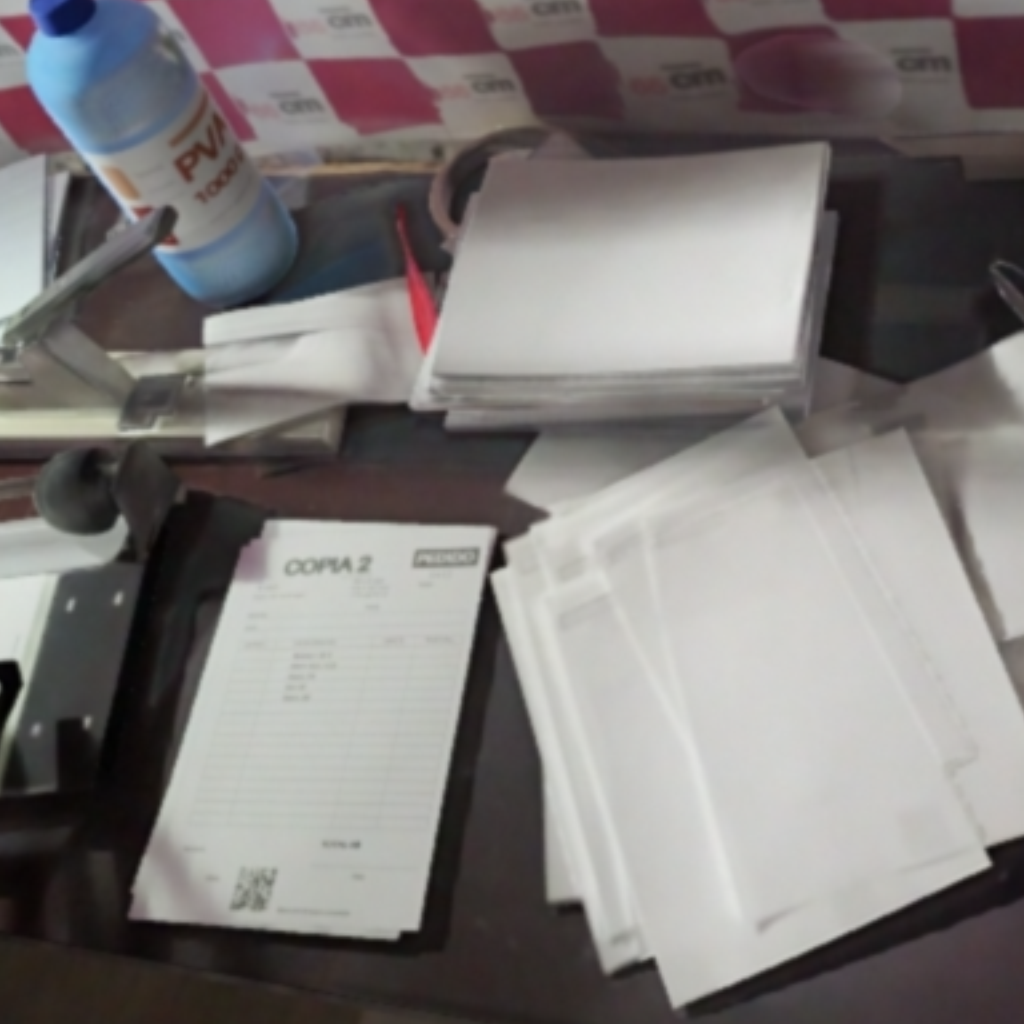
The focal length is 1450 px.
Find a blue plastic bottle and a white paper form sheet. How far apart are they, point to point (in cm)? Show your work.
Blue plastic bottle: pixel (118, 113), depth ≈ 76.4 cm
White paper form sheet: pixel (364, 684), depth ≈ 70.8 cm
Difference across the image ≈ 32.0 cm
Depth difference = 76.4 − 70.8 = 5.6 cm
Straight-line distance = √(difference across the image² + depth difference²) = √(32.0² + 5.6²) = 32.5 cm
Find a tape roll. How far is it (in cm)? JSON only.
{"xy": [526, 137], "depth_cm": 90.4}
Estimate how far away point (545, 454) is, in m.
0.77
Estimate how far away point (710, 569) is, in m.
0.69
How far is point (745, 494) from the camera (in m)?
0.71
